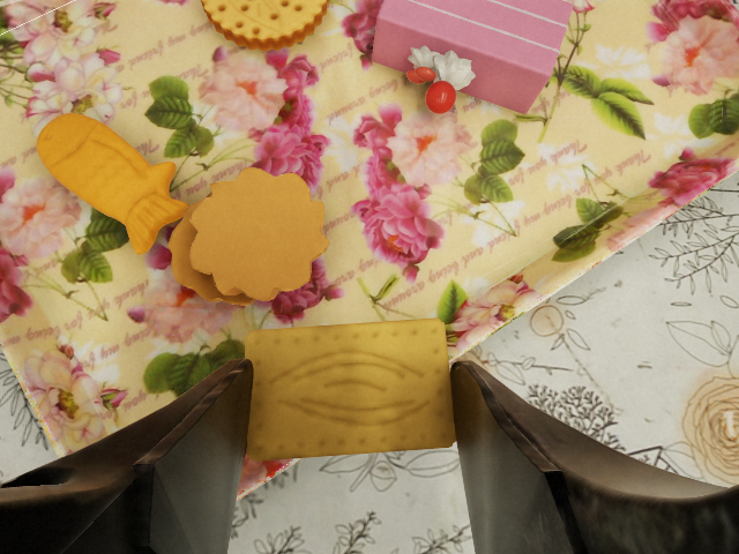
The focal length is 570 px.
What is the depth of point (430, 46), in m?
0.21
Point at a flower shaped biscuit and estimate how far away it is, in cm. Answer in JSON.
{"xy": [270, 255], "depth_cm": 18.2}
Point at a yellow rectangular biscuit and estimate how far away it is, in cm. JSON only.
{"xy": [368, 409], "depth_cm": 14.5}
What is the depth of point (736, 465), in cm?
20.3
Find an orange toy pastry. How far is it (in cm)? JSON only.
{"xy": [102, 185], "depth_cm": 19.7}
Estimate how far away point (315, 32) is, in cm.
23.0
